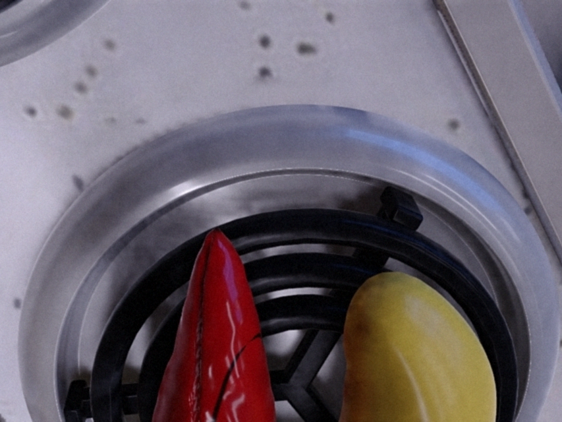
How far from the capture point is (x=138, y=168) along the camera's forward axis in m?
0.17

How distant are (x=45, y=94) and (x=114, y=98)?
0.01 m

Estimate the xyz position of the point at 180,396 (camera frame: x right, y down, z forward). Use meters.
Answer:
(-0.020, 0.038, 0.159)

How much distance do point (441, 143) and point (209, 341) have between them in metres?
0.07

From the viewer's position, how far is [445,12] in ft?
0.55

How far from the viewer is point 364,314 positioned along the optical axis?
0.504 feet

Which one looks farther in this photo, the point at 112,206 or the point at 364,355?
the point at 112,206

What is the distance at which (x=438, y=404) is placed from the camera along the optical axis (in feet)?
0.49

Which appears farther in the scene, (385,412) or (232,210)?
(232,210)

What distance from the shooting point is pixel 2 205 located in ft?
0.60

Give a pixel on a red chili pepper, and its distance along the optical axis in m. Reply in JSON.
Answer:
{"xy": [224, 330], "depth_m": 0.157}

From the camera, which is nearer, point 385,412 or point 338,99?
point 385,412

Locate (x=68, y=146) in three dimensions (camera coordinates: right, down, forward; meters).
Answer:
(-0.048, -0.015, 0.178)

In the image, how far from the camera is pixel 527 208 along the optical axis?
0.19 meters

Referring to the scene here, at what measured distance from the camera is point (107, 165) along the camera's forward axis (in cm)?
18.1

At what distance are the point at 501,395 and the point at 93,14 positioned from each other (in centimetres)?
12.9

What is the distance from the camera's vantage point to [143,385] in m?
0.18

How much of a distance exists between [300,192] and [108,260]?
0.05 m
